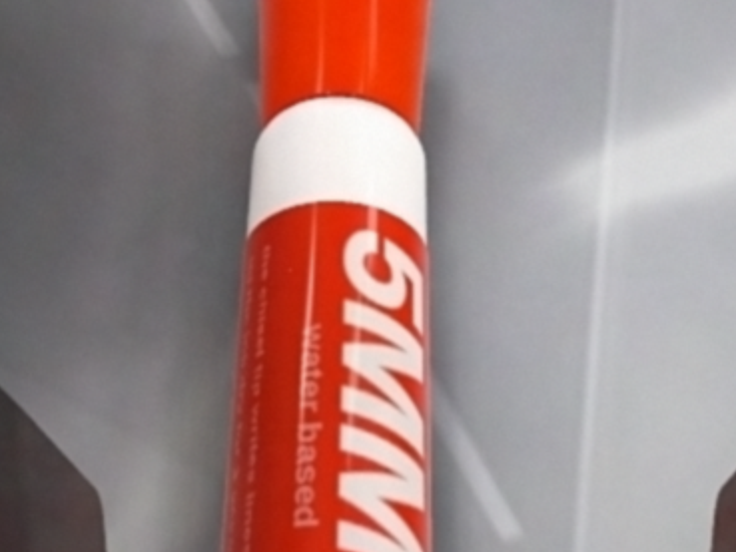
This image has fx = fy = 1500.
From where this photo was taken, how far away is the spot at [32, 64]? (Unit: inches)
The spot at [32, 64] sits about 6.1 inches away.

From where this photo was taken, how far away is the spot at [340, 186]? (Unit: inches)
The spot at [340, 186] sits about 5.3 inches away.

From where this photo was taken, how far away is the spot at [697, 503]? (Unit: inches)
The spot at [697, 503] sits about 5.8 inches away.

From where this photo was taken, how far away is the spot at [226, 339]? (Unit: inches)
The spot at [226, 339] sits about 5.6 inches away.

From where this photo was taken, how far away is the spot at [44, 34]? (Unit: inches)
The spot at [44, 34] sits about 6.3 inches away.

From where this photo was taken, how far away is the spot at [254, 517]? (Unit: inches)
The spot at [254, 517] sits about 4.6 inches away.

